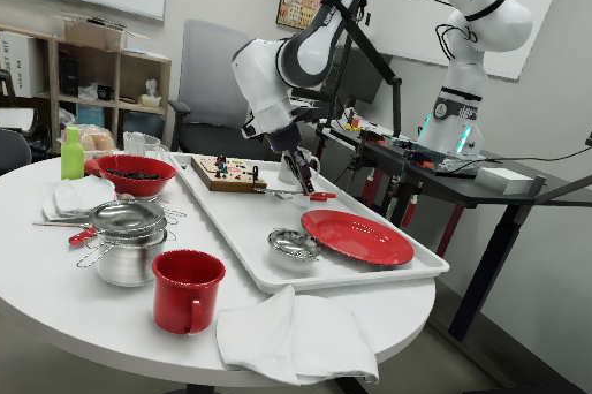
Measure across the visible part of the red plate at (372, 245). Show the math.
True size ≈ 25.4 cm
Edges: (300, 219), (413, 256)
Size in pixels = √((413 − 300)² + (256 − 219)²) = 119 px
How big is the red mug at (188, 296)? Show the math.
True size ≈ 11.7 cm
Edges: (188, 248), (188, 333)
Size in pixels = 333 − 248 = 85 px
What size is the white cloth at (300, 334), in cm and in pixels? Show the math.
True size ≈ 20.8 cm
Edges: (216, 337), (360, 333)
Size in pixels = √((360 − 216)² + (337 − 333)²) = 144 px
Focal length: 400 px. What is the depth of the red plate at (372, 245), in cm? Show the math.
Distance from the camera = focal length × true size / size in pixels = 400 × 25.4 / 119 = 85.4 cm
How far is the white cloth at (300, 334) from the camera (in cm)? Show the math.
Distance from the camera = focal length × true size / size in pixels = 400 × 20.8 / 144 = 57.8 cm
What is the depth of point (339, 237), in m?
0.894
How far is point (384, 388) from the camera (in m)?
1.581
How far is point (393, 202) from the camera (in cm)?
109.9
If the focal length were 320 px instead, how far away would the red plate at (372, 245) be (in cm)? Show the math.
Distance from the camera = focal length × true size / size in pixels = 320 × 25.4 / 119 = 68.3 cm
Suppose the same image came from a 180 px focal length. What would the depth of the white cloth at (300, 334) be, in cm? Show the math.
Distance from the camera = focal length × true size / size in pixels = 180 × 20.8 / 144 = 26.0 cm
